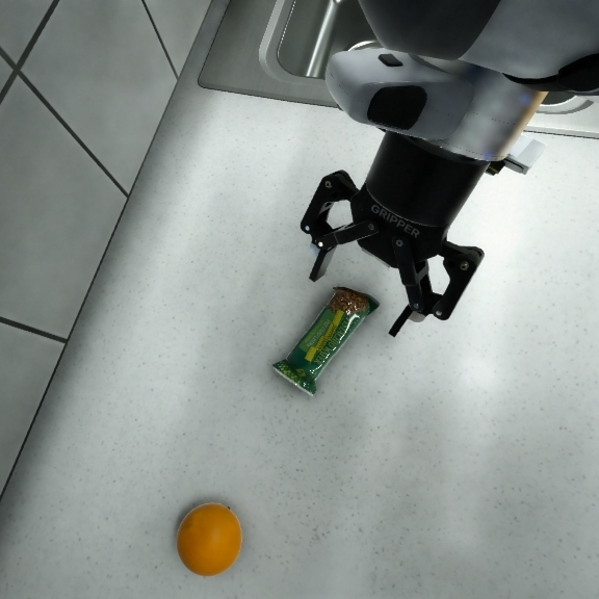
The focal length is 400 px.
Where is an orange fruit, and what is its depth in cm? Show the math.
Location: (200, 551)
Edge pixels: (176, 540), (242, 540)
Size in the image = 242 - 176 = 66 px
Real size ~ 5.9 cm
Distance from the camera = focal length * real size / size in the image = 400 * 5.9 / 66 = 35.8 cm
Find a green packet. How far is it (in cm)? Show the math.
Location: (310, 357)
Edge pixels: (291, 382), (357, 292)
Size in the image = sqrt((357 - 291)**2 + (382 - 292)**2) = 112 px
Real size ~ 12.7 cm
Distance from the camera = focal length * real size / size in the image = 400 * 12.7 / 112 = 45.4 cm
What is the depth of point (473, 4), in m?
0.115
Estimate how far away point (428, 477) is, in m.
0.399
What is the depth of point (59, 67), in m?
0.388
